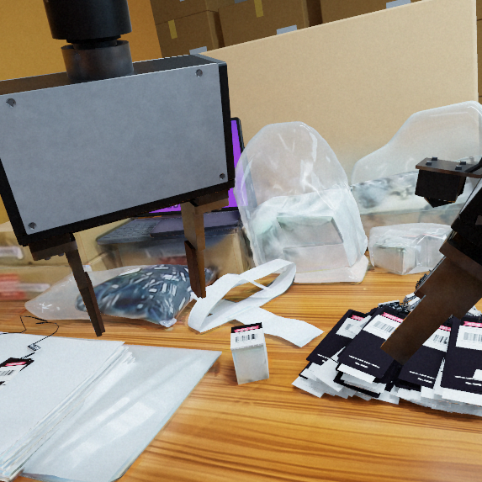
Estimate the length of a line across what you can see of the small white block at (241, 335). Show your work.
Real size: about 3.8 cm
Endpoints: (230, 338), (262, 332)
Size in the image = sqrt((262 - 230)^2 + (338 - 332)^2) = 33 px
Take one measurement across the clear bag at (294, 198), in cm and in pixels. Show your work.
Real size: about 27.2 cm
Endpoints: (272, 123), (320, 282)
Size in the image = sqrt((320 - 272)^2 + (282 - 123)^2) = 166 px
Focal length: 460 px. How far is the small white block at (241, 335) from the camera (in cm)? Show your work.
Depth = focal length * real size / size in the image = 460 * 3.8 / 33 = 53.0 cm
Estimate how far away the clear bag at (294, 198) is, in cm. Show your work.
Depth = focal length * real size / size in the image = 460 * 27.2 / 166 = 75.4 cm
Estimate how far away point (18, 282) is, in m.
0.94
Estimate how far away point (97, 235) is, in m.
0.89
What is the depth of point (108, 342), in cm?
63.2
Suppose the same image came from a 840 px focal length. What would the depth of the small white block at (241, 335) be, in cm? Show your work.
Depth = focal length * real size / size in the image = 840 * 3.8 / 33 = 96.7 cm
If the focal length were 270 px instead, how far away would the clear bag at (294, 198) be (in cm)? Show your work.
Depth = focal length * real size / size in the image = 270 * 27.2 / 166 = 44.2 cm
